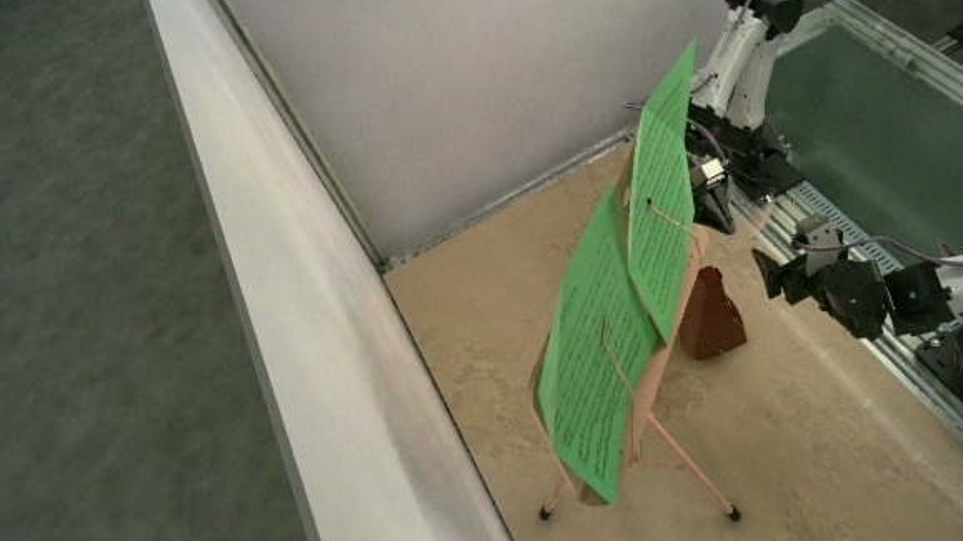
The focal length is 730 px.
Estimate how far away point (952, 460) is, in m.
1.142
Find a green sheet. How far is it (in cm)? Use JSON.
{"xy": [658, 273], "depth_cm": 84.7}
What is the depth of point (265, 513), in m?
2.145
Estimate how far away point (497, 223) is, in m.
1.617
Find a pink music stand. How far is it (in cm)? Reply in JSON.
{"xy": [693, 263], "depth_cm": 93.4}
